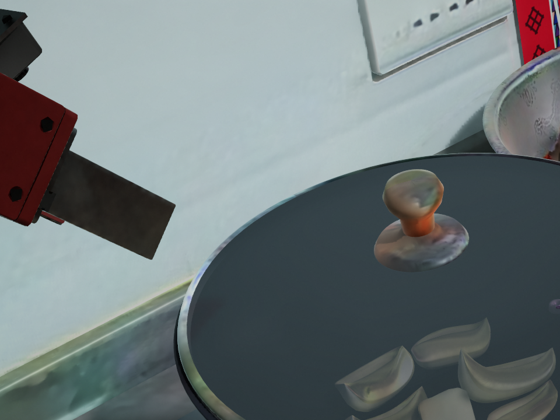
How far is pixel (84,366) from me, looking through this camera? 43.3 inches
Answer this for the image: pixel (11,332) closer to the camera than pixel (417,139)? yep
How far would I have to move to get from pixel (90,97) to pixel (440,127) in a straight line? 14.2 inches
Tell me how far into the scene pixel (81,250) sits, measured from the camera. 42.5 inches
Tell me how far it is between pixel (11,332) and pixel (417,139). 16.4 inches
